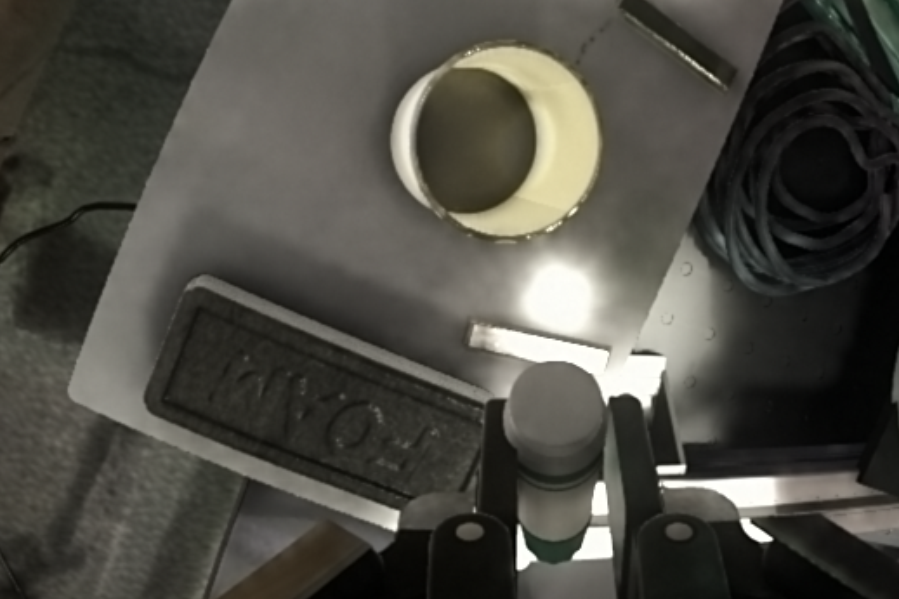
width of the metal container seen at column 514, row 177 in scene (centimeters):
6
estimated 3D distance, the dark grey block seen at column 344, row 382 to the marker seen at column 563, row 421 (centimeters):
17
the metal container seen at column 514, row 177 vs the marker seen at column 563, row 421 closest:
marker
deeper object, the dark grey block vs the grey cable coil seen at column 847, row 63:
grey cable coil
